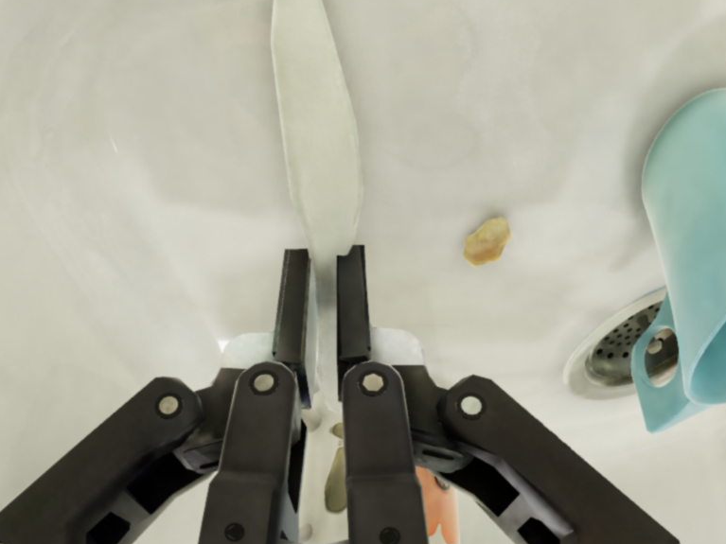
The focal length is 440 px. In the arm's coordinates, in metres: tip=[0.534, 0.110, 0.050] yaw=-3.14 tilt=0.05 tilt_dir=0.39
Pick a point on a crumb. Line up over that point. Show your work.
Crumb: pixel (494, 233)
Spot straight below the gripper: (335, 210)
Gap right in the image ≈ 0.053 m
Gap up in the image ≈ -0.003 m
Image right, in the arm's axes = (cos(yaw), sin(yaw)) = (cos(-3.14), sin(-3.14)) = (-1.000, -0.002)
Image up, in the arm's axes = (-sin(yaw), cos(yaw)) = (0.002, -1.000)
Move = gap right * image right + gap up * image up = 0.053 * (-1.000, -0.002) + (-0.003) * (0.002, -1.000) = (-0.053, 0.003) m
New position = tip + move = (0.534, 0.110) + (-0.053, 0.003) = (0.481, 0.113) m
Distance to move = sqrt((-0.053)^2 + 0.003^2) = 0.053 m
Lined up already (within 0.02 m)? 0.053 >= 0.02, so no
